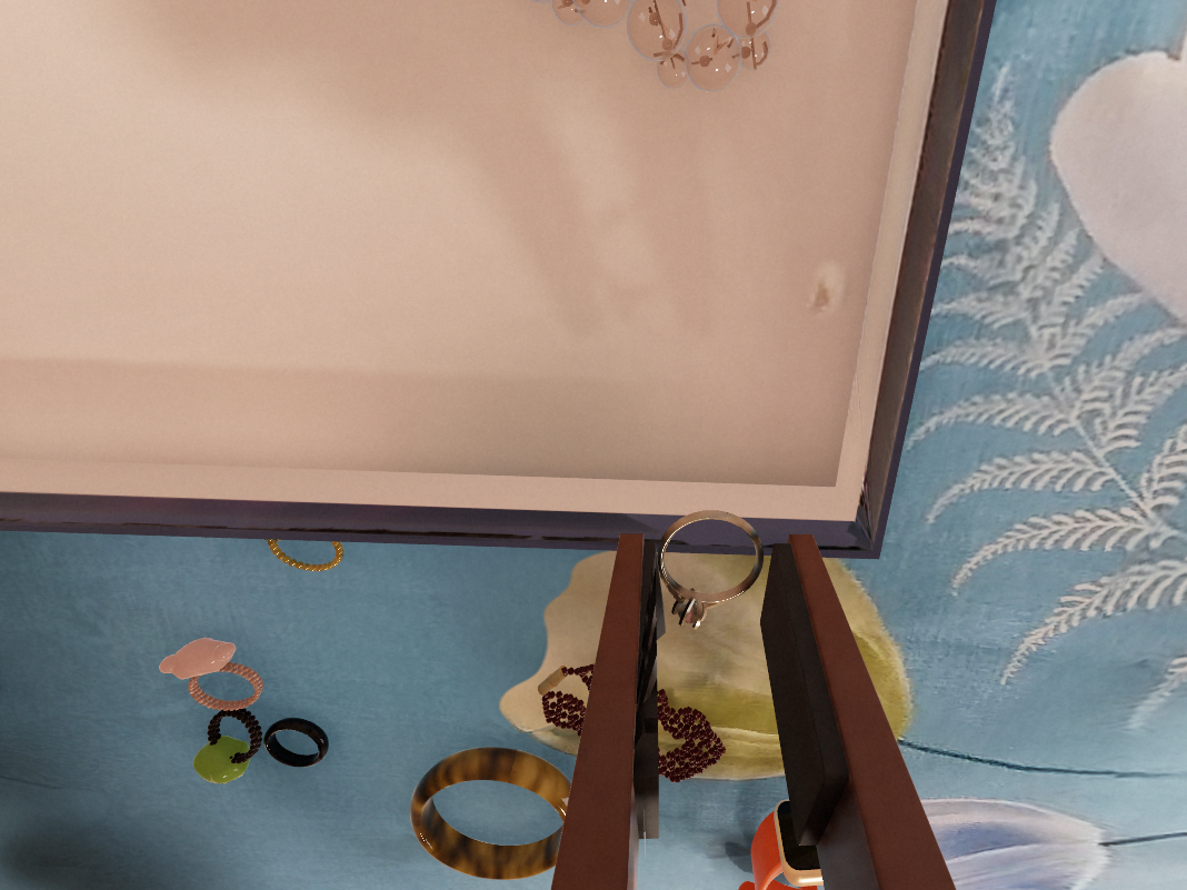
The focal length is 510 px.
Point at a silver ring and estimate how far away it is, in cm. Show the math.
Position in the image: (691, 610)
Endpoints: (667, 588), (751, 526)
Size in pixels = √((751 − 667)² + (588 − 526)²) = 104 px
Real size ≈ 2.1 cm
Distance from the camera = focal length × real size ÷ size in pixels = 510 × 2.1 ÷ 104 = 10.3 cm
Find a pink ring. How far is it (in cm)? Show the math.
Position in the image: (219, 657)
Endpoints: (184, 646), (251, 704)
Size in pixels = √((251 − 184)² + (704 − 646)²) = 89 px
Real size ≈ 3.1 cm
Distance from the camera = focal length × real size ÷ size in pixels = 510 × 3.1 ÷ 89 = 17.8 cm
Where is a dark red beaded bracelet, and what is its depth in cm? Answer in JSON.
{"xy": [704, 760], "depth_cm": 18.3}
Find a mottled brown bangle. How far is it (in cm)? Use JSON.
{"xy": [487, 758], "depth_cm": 17.9}
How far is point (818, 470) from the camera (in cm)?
14.6
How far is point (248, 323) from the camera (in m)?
0.134
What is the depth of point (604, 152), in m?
0.120
